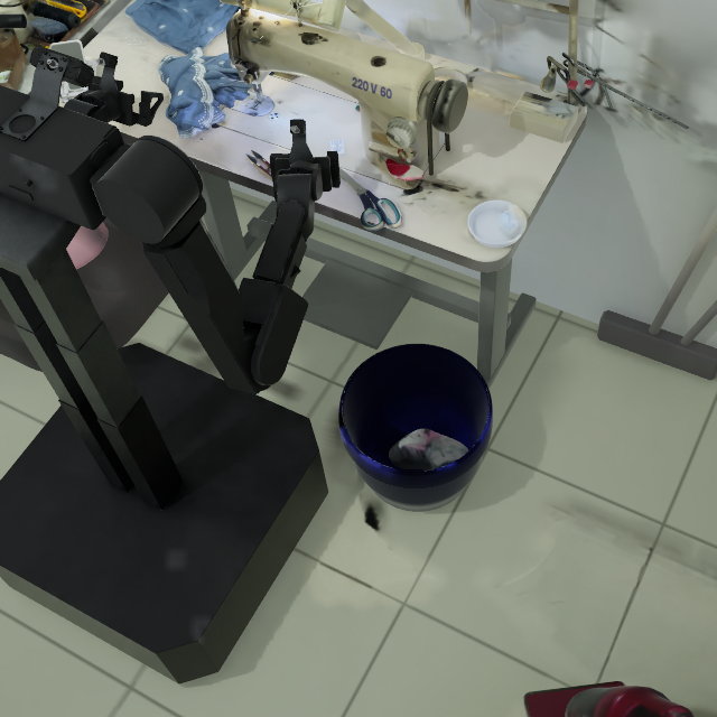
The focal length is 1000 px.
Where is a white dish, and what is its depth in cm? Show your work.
Position in the image: (501, 230)
Endpoints: (467, 224), (526, 224)
Span in the image = 526 - 467 = 59 px
True span ≈ 10.9 cm
Distance = focal length × true span / span in the image = 1000 × 10.9 / 59 = 184.7 cm
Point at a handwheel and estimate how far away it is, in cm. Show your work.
Position in the image: (448, 113)
Endpoints: (440, 131), (458, 80)
Span in the image = √((458 - 440)² + (131 - 80)²) = 54 px
True span ≈ 9.6 cm
Distance = focal length × true span / span in the image = 1000 × 9.6 / 54 = 177.8 cm
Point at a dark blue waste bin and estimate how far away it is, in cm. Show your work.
Position in the image: (431, 415)
Endpoints: (415, 344), (415, 511)
Span in the image = 511 - 344 = 167 px
True span ≈ 39.0 cm
Distance = focal length × true span / span in the image = 1000 × 39.0 / 167 = 233.5 cm
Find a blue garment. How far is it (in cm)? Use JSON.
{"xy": [207, 80], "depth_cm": 212.3}
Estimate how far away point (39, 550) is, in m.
2.134
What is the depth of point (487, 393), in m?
2.240
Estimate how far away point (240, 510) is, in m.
2.151
